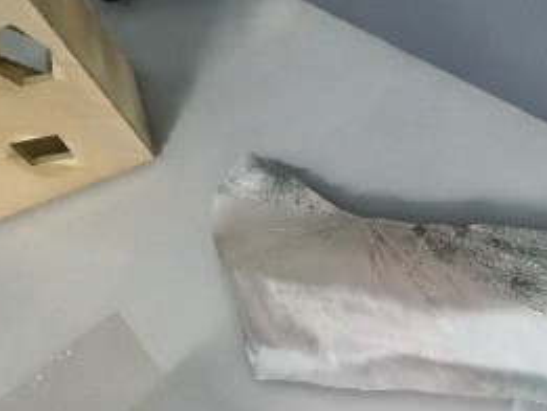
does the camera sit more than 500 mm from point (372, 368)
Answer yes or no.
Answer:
no
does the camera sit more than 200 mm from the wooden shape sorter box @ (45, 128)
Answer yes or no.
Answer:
yes
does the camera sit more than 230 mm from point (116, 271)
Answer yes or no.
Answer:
yes
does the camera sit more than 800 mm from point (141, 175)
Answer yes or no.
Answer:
no
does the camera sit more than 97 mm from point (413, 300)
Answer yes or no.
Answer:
yes
